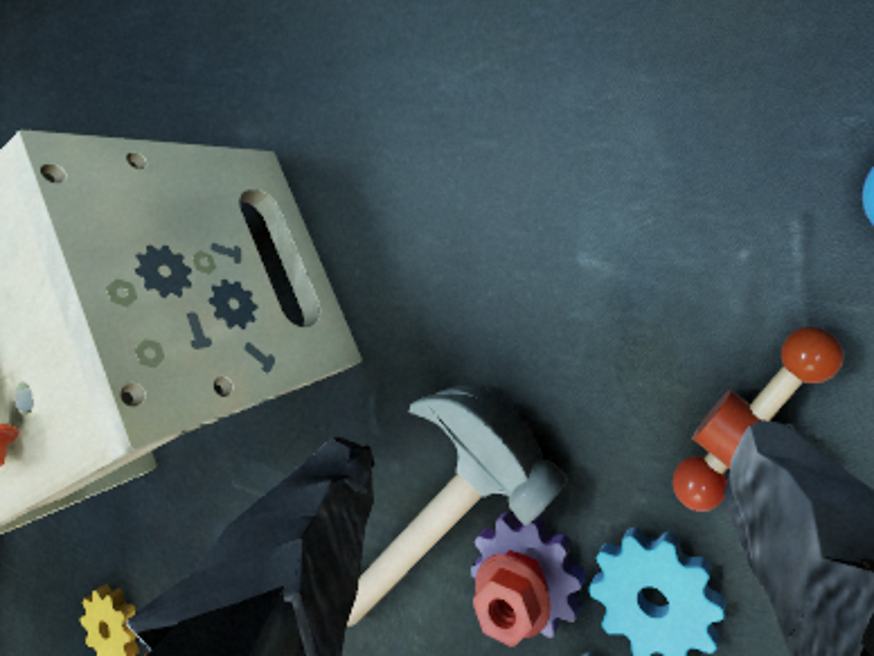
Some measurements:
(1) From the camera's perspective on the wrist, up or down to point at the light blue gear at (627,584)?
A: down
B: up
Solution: A
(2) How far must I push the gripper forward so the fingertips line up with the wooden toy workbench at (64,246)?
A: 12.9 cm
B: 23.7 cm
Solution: A
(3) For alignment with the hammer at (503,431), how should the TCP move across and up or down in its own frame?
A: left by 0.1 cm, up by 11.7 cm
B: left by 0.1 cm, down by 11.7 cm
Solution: B
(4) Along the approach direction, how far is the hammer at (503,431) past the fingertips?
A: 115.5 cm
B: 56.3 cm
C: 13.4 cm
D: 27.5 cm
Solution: C
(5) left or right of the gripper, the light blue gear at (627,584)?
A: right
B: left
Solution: A
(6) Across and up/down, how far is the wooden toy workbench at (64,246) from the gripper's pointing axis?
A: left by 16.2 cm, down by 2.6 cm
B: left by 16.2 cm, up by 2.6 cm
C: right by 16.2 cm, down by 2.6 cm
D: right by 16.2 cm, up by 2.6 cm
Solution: A
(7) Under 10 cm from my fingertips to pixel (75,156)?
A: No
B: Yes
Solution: A
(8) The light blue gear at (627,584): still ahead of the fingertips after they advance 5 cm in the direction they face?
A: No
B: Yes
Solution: B
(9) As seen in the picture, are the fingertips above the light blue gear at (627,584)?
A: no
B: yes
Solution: B
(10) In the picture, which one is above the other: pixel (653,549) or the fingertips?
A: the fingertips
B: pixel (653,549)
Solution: A
